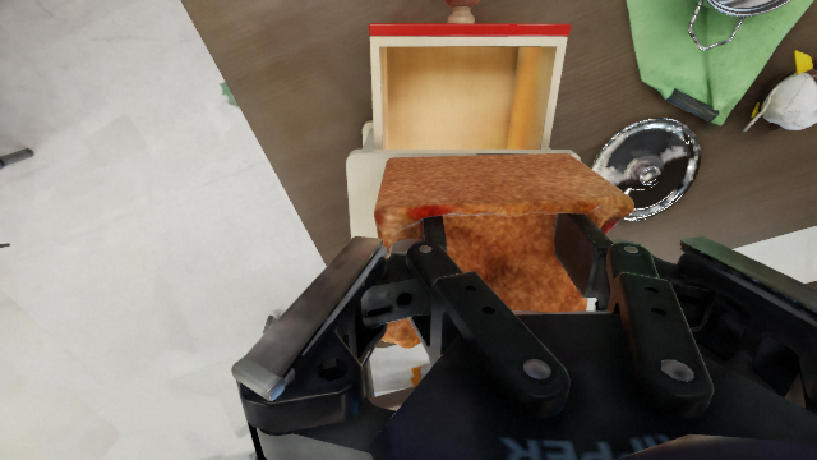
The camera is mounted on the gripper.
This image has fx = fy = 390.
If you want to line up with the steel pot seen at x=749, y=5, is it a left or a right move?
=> Right.
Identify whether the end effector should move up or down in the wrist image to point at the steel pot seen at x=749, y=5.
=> Up.
